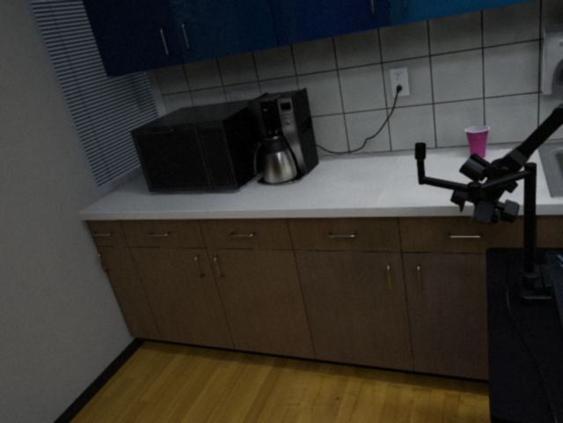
further back: pixel (x=371, y=17) or the microwave door at pixel (x=175, y=151) ... The microwave door at pixel (x=175, y=151).
pixel (x=212, y=374) z distance from camera ... 2.3 metres.
the cabinet door at pixel (x=186, y=292) z distance from camera ... 2.3 metres.
distance pixel (x=220, y=251) to the cabinet door at pixel (x=186, y=292) ... 0.3 metres.
pixel (x=220, y=251) camera range ... 2.1 metres.
